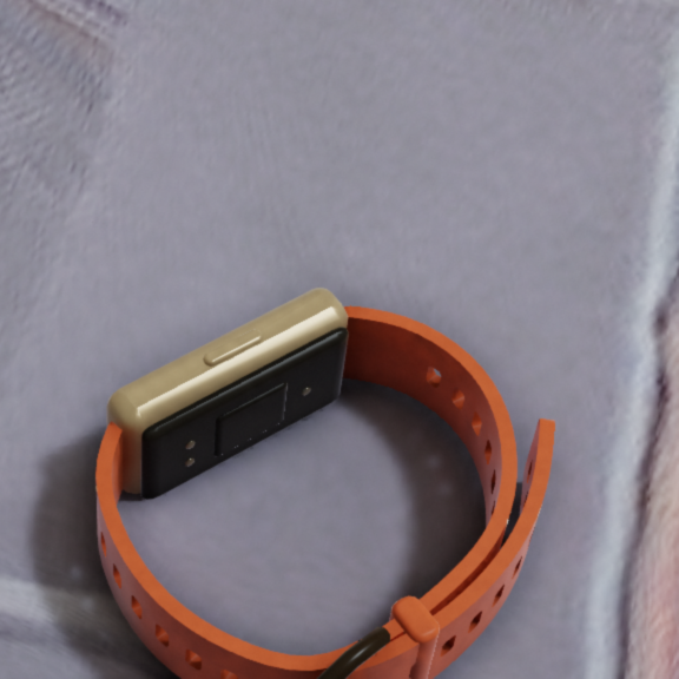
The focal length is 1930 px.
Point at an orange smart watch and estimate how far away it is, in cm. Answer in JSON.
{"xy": [179, 435], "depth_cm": 30.6}
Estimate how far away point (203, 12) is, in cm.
38.8
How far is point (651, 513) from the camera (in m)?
0.320
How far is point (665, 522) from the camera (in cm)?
31.9
